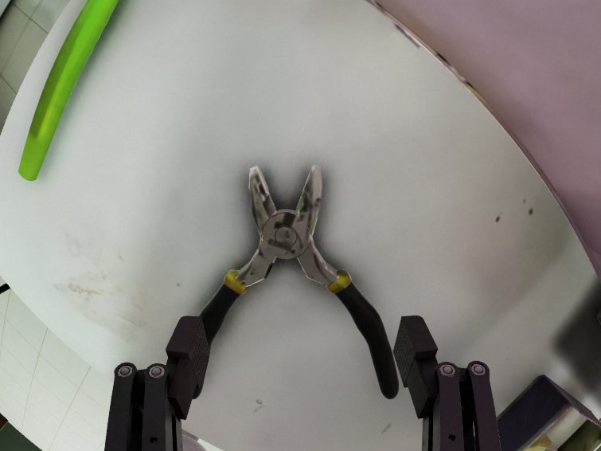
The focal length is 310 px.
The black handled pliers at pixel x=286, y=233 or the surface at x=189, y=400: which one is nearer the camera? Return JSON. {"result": "surface at x=189, y=400"}
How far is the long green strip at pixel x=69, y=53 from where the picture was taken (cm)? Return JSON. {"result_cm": 11.5}
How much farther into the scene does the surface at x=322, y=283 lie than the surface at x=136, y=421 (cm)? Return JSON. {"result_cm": 8.2}
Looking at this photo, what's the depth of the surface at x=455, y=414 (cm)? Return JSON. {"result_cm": 6.1}
